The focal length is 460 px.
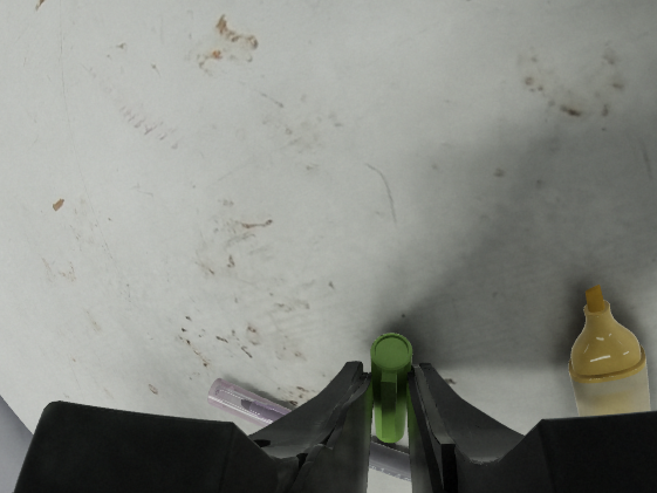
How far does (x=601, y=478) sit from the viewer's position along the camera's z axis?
0.026 metres

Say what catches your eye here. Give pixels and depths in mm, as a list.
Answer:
- pale purple pen cap (260,416): 184 mm
- green pen cap (392,356): 132 mm
- highlighter pen (600,385): 109 mm

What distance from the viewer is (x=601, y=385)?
0.356ft

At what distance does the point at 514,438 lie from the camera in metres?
0.071

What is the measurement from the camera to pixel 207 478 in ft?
0.103

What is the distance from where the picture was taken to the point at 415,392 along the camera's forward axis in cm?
11.3

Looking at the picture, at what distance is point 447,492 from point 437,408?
1.20 inches

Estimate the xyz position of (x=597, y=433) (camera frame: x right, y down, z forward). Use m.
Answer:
(0.020, 0.014, 0.029)

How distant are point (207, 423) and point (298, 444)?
3.9 centimetres

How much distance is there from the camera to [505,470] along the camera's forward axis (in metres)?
0.038

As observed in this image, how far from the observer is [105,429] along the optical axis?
0.035m

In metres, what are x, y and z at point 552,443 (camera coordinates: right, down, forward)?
(0.016, 0.014, 0.029)

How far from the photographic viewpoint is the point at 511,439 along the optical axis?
0.071 metres

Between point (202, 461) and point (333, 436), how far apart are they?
0.151 feet
